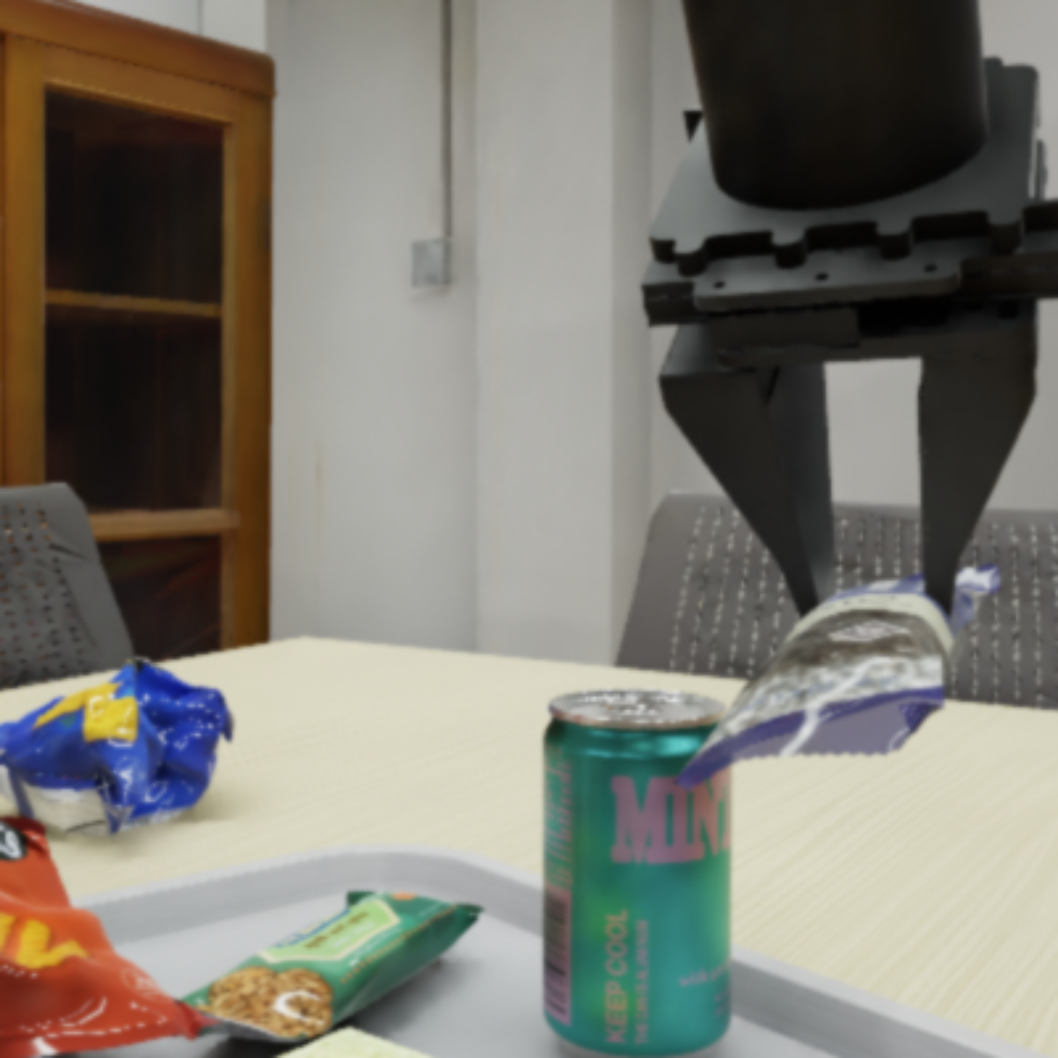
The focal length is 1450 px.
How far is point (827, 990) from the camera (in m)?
0.452
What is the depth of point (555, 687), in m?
1.115
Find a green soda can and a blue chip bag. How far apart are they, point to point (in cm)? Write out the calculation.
Green soda can: pixel (623, 953), depth ≈ 42.0 cm
Blue chip bag: pixel (164, 742), depth ≈ 72.9 cm
Difference across the image ≈ 19.5 cm
Depth difference = 72.9 - 42.0 = 30.9 cm
Distance = √(difference across the image² + depth difference²) = √(19.5² + 30.9²) = 36.5 cm
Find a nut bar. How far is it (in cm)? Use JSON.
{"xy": [819, 684], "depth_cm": 24.7}
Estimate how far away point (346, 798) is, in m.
0.773
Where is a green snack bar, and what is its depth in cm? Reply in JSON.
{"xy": [362, 943], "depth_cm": 46.9}
